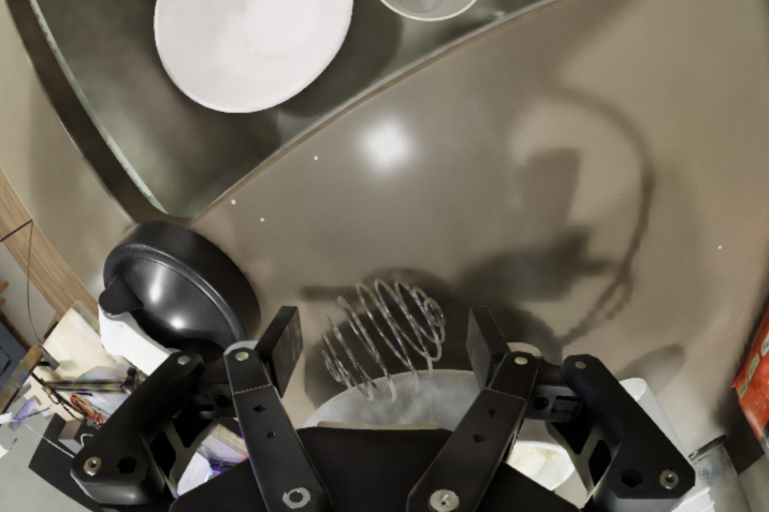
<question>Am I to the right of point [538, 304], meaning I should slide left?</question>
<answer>No.</answer>
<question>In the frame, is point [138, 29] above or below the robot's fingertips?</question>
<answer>In the frame, point [138, 29] is above the robot's fingertips.</answer>
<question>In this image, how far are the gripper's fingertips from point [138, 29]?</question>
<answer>I estimate 27.7 centimetres.</answer>
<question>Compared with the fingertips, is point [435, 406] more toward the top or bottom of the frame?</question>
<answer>Point [435, 406] is nearer the bottom of the frame than the fingertips.</answer>
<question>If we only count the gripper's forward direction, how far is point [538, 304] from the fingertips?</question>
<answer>1.6 centimetres.</answer>
